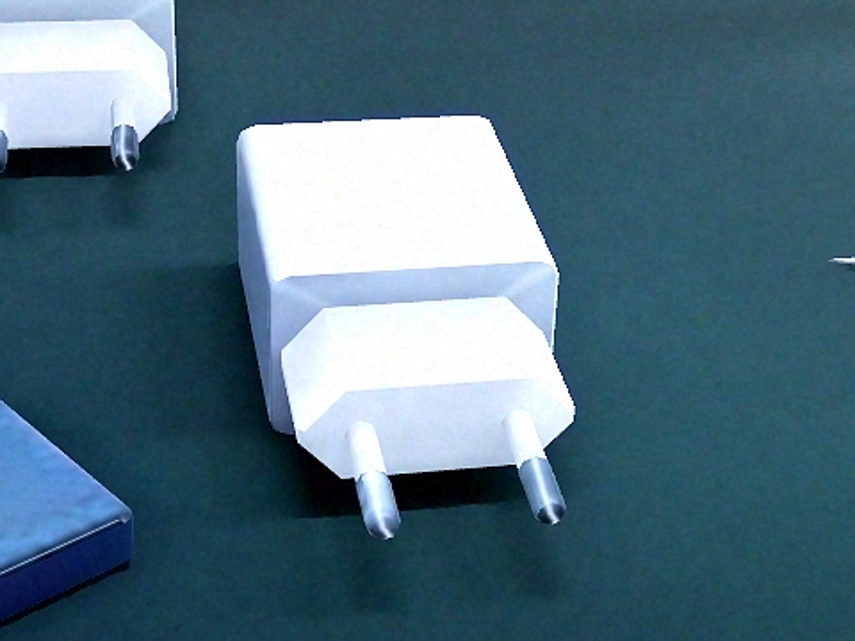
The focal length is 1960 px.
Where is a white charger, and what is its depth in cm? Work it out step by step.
Pixel: (414, 349)
Edge pixels: (253, 338), (555, 312)
Apparent size = √((555 - 253)² + (338 - 312)²) = 303 px
Real size ≈ 4.0 cm
Depth = focal length · real size / apparent size = 1960 · 4.0 / 303 = 25.9 cm
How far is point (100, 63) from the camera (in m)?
0.305
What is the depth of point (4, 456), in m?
0.237
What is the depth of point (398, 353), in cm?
23.9
